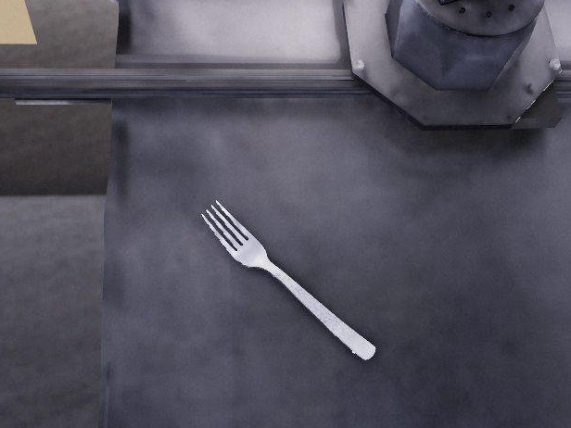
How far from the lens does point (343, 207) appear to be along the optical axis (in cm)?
60.2

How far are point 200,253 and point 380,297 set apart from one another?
6.34 inches

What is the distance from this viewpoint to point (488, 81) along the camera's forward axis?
0.610 m

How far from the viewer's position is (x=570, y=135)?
2.143 ft

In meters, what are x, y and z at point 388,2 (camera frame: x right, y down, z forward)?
(0.102, -0.207, 0.661)

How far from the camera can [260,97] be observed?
645mm

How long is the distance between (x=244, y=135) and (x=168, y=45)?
129 millimetres

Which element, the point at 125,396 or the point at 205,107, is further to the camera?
the point at 205,107

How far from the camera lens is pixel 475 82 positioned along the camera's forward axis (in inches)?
24.08

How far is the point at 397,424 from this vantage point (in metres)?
0.518

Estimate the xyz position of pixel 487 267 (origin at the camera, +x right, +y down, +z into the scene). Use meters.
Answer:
(0.180, 0.048, 0.585)

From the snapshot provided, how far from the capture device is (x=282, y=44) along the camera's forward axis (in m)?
0.681

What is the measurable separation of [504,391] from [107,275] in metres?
0.347

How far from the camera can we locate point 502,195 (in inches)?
24.33

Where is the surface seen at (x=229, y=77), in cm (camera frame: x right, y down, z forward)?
(-5.3, -13.0, 63.8)

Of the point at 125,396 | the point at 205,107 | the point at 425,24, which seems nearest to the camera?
the point at 125,396

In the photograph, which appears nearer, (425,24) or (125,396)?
(125,396)

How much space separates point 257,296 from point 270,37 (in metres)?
0.280

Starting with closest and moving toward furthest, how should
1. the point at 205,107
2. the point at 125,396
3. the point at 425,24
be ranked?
1. the point at 125,396
2. the point at 425,24
3. the point at 205,107

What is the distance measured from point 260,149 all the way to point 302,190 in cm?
5.8

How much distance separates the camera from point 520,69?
637 mm

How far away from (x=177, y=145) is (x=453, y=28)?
265 mm
